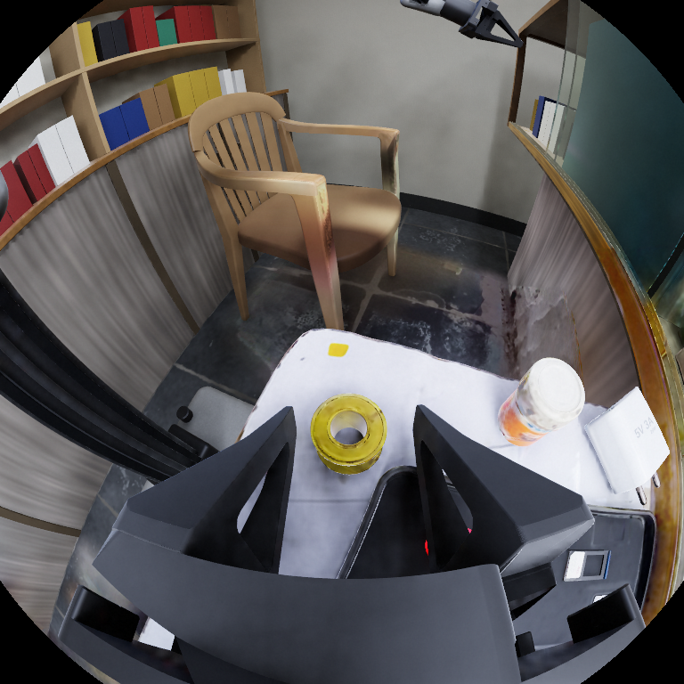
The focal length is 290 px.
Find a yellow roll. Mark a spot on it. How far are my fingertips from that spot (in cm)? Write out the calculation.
Where the fingertips would meet: pixel (354, 418), depth ≈ 11.3 cm
Yellow roll: pixel (354, 462), depth ≈ 10.3 cm
Forward = object depth - fingertip depth = 10.3 - 11.3 = -1.0 cm
Right of the fingertips ≈ 0.0 cm
Down from the fingertips ≈ 1.5 cm
Straight-line distance = sqrt(forward^2 + right^2 + down^2) = sqrt((-1.0)^2 + 0.0^2 + 1.5^2) = 1.8 cm
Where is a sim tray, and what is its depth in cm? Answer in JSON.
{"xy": [577, 566], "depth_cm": 7.2}
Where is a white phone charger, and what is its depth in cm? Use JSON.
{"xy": [639, 443], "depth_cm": 8.1}
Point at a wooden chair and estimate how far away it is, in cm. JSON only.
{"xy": [327, 213], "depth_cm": 56.2}
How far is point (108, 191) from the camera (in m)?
0.555
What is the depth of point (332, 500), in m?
0.112
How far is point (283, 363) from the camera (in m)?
0.157
